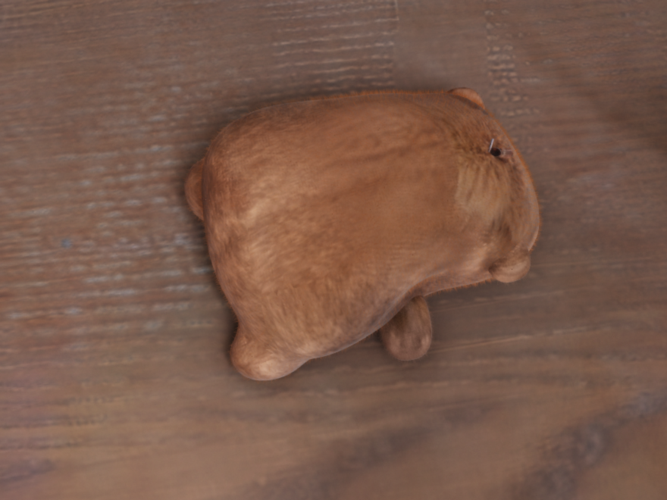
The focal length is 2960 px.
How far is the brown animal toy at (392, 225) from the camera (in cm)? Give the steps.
Actual span ≈ 10.8 cm
Edges: (208, 250), (541, 205)
Span in the image = √((541 − 208)² + (250 − 205)²) = 336 px
Distance from the camera = focal length × actual span / span in the image = 2960 × 10.8 / 336 = 95.1 cm
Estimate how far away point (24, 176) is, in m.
0.989
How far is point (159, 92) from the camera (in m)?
1.004
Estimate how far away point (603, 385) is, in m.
0.975
